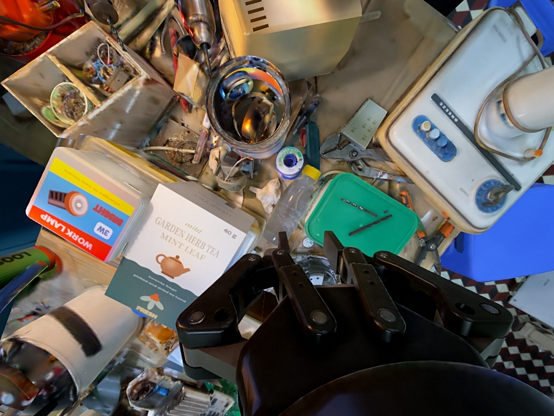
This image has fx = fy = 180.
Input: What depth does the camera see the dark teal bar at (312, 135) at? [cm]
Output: Around 33.1 centimetres
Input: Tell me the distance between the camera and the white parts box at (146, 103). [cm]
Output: Around 28.3 centimetres
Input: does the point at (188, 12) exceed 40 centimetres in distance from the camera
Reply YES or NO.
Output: NO
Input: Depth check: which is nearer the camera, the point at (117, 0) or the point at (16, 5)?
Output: The point at (16, 5)
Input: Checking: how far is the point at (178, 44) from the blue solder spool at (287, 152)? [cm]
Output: Around 24.3 centimetres
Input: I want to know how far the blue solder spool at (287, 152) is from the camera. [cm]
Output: Around 31.5 centimetres
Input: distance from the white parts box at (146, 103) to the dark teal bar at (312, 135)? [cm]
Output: Around 27.8 centimetres
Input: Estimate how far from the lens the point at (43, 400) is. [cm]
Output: Around 21.4 centimetres
